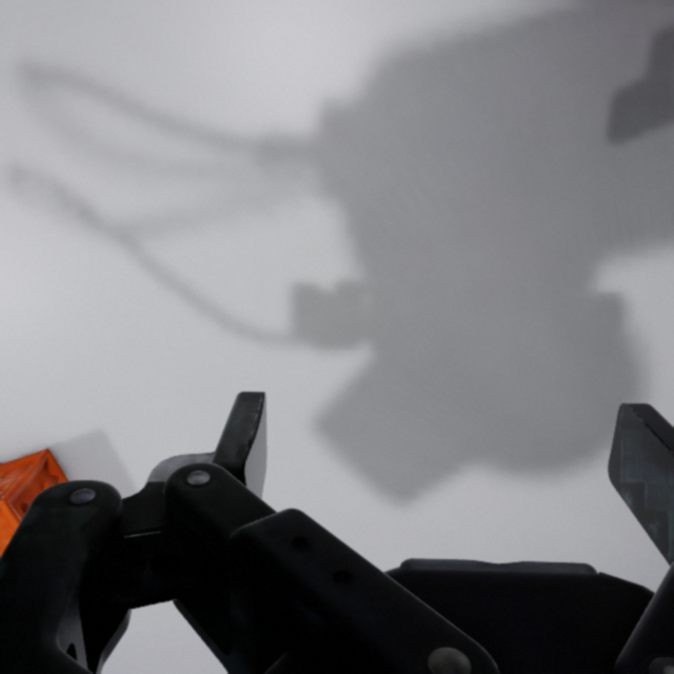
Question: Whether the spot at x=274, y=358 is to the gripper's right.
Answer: no

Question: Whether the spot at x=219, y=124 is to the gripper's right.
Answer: no

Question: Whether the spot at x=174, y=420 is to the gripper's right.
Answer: no

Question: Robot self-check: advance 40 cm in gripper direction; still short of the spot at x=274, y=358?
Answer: no

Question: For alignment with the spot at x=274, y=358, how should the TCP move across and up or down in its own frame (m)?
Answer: 0.062 m left, 0.059 m down

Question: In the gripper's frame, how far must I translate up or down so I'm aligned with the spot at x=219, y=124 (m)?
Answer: 0.064 m up

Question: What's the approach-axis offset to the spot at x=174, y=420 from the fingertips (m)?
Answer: 0.177 m

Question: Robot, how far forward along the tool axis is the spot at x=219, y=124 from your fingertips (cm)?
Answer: 17.5 cm

